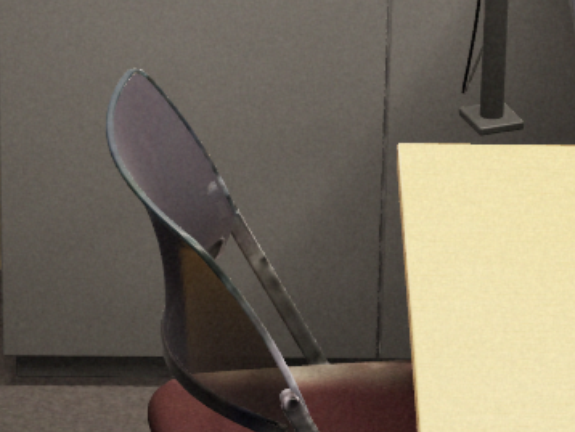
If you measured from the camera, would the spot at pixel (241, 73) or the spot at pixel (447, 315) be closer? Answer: spot at pixel (447, 315)
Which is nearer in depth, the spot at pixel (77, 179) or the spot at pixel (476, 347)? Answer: spot at pixel (476, 347)
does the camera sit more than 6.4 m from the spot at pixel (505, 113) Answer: No
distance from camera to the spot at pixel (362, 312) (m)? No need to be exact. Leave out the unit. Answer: 6.1
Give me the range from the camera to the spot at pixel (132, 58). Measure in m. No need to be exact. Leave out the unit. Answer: 5.9
